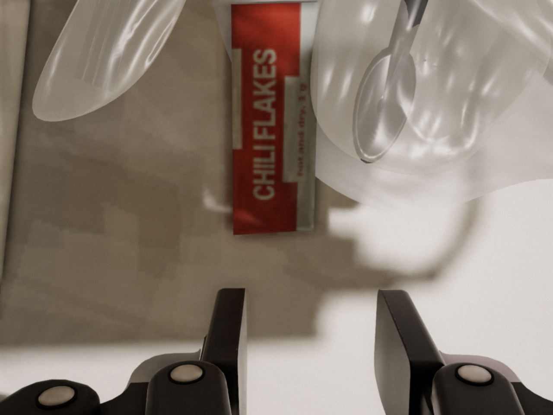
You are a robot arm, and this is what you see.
I need the width of the red spice packet at column 257, row 102. (Unit: inches) Number only. 1.0
Need to know how long the red spice packet at column 257, row 102 is before moving on. (Unit: inches) Number only. 2.6
Please tell me the depth of the plastic cutlery at column 107, row 64 as seen from the camera. (Unit: inches) Number only. 5.9
